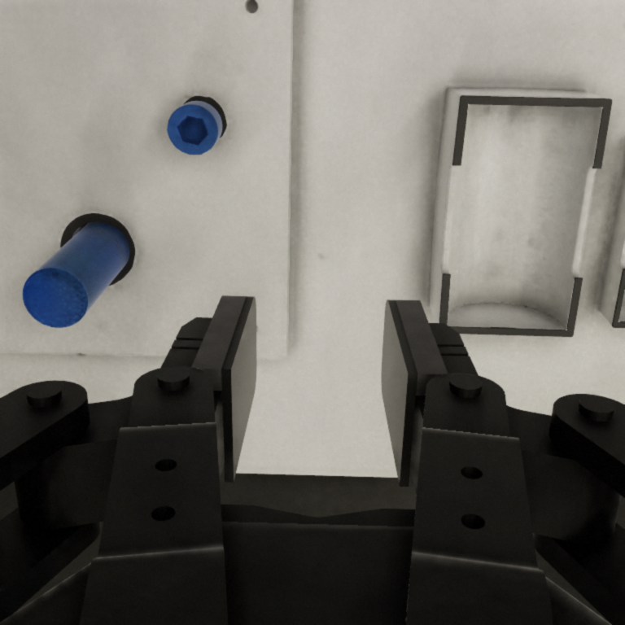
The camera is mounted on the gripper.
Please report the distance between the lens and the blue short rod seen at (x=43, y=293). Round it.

Approximately 18 centimeters

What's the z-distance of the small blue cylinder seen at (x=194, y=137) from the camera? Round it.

Approximately 19 centimeters

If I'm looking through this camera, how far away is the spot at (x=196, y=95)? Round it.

Approximately 20 centimeters

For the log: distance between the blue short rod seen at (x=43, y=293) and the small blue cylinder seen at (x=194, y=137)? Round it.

Approximately 5 centimeters

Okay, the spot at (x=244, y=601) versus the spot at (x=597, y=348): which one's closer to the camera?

The spot at (x=244, y=601)

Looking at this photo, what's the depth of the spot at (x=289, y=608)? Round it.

Approximately 7 centimeters

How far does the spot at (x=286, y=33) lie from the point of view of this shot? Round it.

Approximately 20 centimeters

